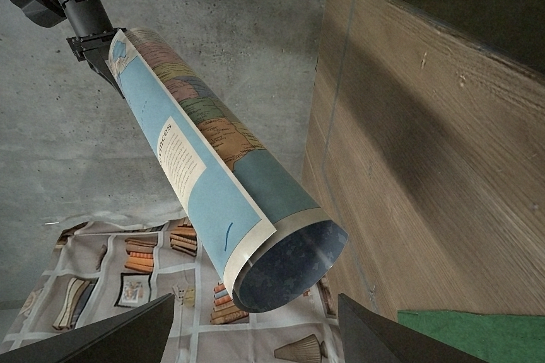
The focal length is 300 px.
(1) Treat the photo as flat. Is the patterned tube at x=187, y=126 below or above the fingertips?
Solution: Above
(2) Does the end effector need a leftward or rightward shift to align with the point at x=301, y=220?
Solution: Right
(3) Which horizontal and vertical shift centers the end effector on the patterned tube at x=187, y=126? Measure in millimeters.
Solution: Left: 74 mm, then up: 122 mm
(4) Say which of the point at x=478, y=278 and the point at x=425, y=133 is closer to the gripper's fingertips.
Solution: The point at x=478, y=278
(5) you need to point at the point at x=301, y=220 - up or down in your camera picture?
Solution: Up
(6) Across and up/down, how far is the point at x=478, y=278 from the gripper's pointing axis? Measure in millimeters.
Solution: Right: 225 mm, then down: 26 mm
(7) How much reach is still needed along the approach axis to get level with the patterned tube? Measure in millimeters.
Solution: 125 mm
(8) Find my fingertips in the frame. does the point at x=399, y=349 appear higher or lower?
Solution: Lower
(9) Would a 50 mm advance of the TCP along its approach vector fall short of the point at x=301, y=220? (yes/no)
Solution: Yes
